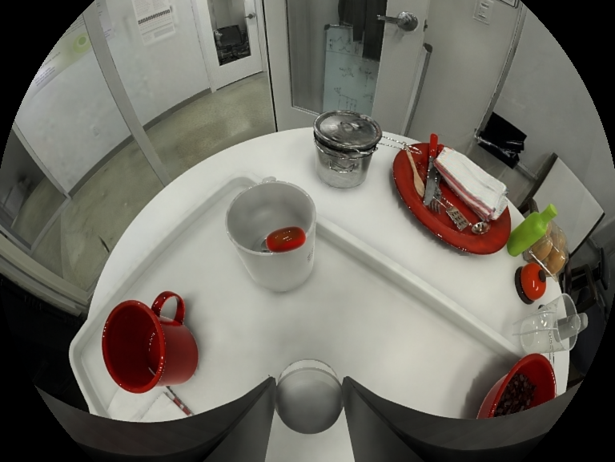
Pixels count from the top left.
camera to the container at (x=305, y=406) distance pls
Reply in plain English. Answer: 70 mm from the camera.
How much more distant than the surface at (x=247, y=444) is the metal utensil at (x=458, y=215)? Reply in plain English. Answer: It's 255 mm farther away.
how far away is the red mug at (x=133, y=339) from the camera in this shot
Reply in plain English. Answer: It's roughly 171 mm from the lens.
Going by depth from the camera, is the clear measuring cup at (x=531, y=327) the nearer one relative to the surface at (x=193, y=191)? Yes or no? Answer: Yes
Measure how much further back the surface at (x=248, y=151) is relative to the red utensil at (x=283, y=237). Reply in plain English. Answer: About 307 mm.
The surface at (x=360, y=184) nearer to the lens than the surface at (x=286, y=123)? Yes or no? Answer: Yes
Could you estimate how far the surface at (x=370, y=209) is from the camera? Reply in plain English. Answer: I'd estimate 314 mm.
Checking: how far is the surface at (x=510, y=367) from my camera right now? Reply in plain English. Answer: Its depth is about 165 mm.
